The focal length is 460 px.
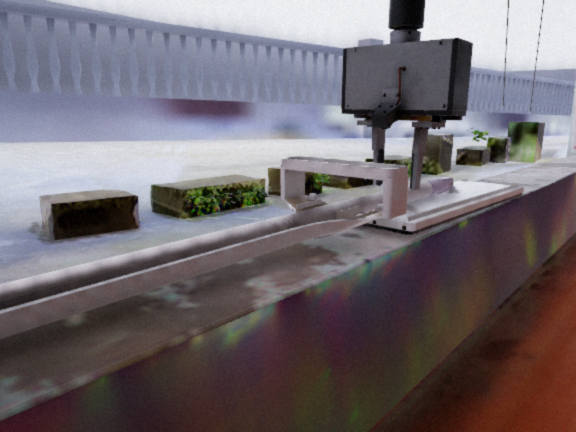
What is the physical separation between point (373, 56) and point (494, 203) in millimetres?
312

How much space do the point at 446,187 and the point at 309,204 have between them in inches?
10.38

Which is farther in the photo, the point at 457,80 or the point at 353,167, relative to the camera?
the point at 457,80

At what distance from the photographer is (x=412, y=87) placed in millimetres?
532

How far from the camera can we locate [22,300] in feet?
0.873

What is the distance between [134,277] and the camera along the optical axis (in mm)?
308

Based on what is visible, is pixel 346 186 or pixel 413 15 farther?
pixel 346 186

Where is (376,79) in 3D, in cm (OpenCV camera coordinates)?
(11.0, -16.9, 56.3)

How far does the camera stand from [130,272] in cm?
31.3

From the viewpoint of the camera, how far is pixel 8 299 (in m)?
0.262

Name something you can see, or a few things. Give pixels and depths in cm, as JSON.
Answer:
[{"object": "weathered rectangular block", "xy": [98, 203], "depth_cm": 128.1}]

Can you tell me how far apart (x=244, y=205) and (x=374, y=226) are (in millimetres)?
1183

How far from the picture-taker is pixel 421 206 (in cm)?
58.2

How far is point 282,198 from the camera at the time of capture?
0.528m

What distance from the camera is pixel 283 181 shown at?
1.714ft

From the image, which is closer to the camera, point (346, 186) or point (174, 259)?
point (174, 259)

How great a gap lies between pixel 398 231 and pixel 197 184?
115.6 cm

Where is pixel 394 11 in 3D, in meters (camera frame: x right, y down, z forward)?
(0.125, -0.241, 0.535)
